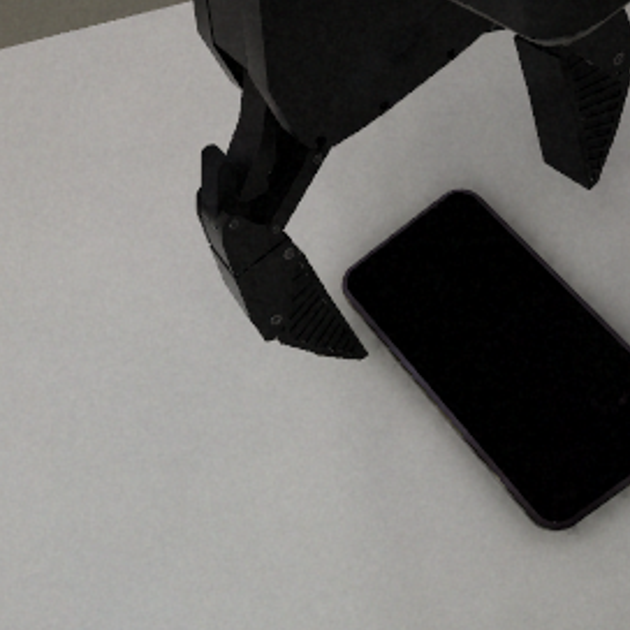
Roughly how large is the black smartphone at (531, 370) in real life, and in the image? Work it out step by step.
True size ≈ 15.2 cm
Edge pixels: (406, 222), (629, 486)
Size in the image = √((629 − 406)² + (486 − 222)²) = 346 px
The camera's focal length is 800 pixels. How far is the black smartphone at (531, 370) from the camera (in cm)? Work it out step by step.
Depth = focal length × true size ÷ size in the image = 800 × 15.2 ÷ 346 = 35.1 cm
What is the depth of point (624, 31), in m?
0.278
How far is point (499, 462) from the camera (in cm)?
34.3
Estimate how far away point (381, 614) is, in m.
0.356
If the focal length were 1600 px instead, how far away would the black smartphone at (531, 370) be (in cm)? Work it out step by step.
Depth = focal length × true size ÷ size in the image = 1600 × 15.2 ÷ 346 = 70.3 cm
